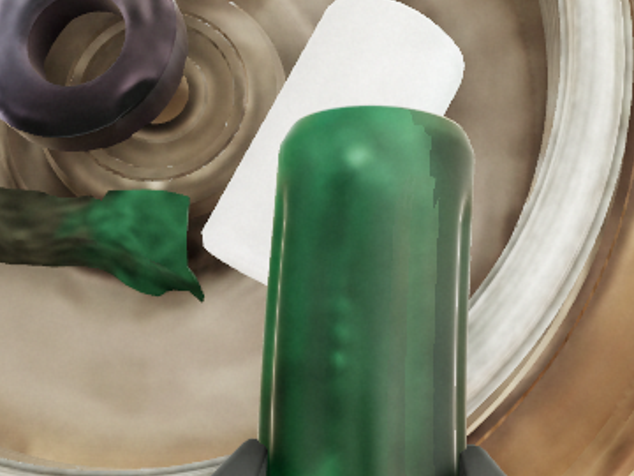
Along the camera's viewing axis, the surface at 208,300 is 17.6 centimeters out.
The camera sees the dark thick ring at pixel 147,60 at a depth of 16.9 centimeters.
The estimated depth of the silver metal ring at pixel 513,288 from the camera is 14.0 centimeters.
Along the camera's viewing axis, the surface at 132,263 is 17.3 centimeters out.
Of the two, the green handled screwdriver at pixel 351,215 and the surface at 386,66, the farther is the surface at 386,66.
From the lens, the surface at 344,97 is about 15.6 centimeters away.
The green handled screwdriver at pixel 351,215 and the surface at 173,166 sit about 7.6 centimeters from each other.
